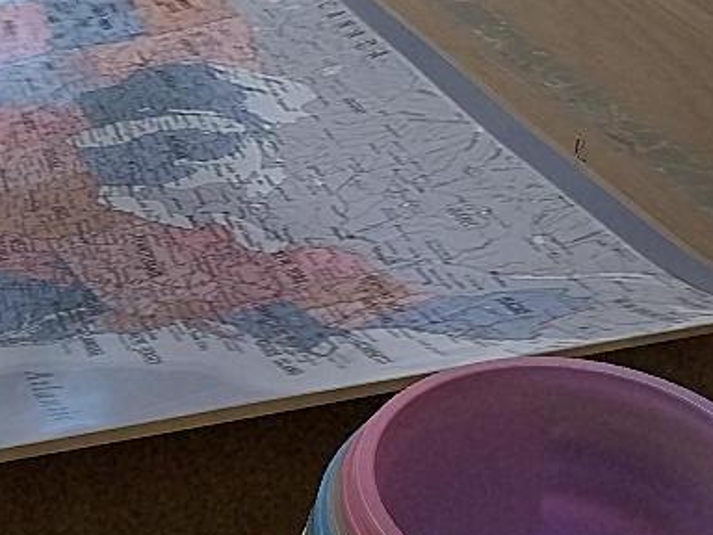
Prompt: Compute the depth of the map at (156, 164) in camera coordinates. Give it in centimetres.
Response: 45.5 centimetres

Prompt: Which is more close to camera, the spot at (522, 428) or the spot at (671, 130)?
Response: the spot at (522, 428)

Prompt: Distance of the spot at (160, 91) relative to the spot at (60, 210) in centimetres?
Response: 10.7 centimetres

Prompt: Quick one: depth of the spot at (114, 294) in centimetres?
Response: 37.0 centimetres

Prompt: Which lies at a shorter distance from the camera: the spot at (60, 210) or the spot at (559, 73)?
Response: the spot at (60, 210)

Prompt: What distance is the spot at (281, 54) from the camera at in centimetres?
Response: 54.6 centimetres

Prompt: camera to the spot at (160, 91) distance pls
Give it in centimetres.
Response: 51.2 centimetres

